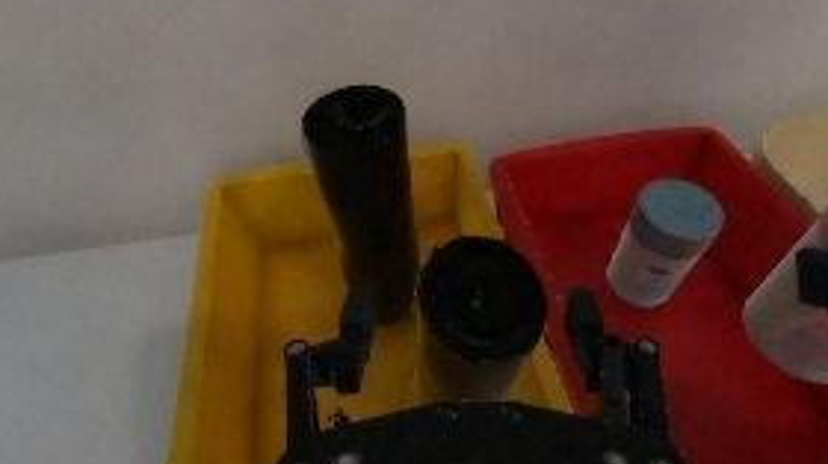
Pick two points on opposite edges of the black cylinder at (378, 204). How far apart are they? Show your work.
Actual size ≈ 4.3 cm
Edge pixels: (328, 210), (413, 201)
Apparent size = √((413 - 328)² + (210 - 201)²) = 85 px
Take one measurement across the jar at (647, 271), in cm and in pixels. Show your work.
Actual size ≈ 4.5 cm
Edge pixels: (612, 255), (676, 284)
Apparent size = √((676 - 612)² + (284 - 255)²) = 70 px
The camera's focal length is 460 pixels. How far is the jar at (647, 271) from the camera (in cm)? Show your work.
Depth = focal length · actual size / apparent size = 460 · 4.5 / 70 = 29.6 cm
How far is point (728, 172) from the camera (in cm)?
33.2
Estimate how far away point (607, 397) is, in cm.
12.2
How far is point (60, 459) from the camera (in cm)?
26.7
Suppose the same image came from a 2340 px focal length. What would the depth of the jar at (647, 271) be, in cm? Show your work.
Depth = focal length · actual size / apparent size = 2340 · 4.5 / 70 = 150.4 cm
